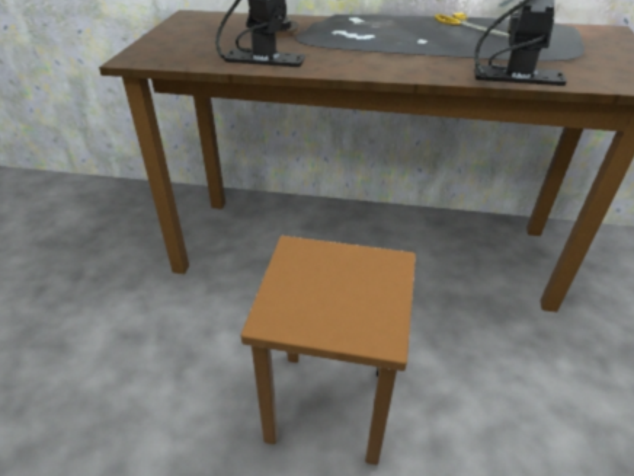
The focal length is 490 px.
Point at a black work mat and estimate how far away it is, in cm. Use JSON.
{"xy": [431, 31], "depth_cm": 140.7}
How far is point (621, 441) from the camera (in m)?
1.256
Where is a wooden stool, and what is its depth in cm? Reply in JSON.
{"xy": [345, 290], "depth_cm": 104.7}
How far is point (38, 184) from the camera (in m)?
2.173
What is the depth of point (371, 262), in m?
1.111
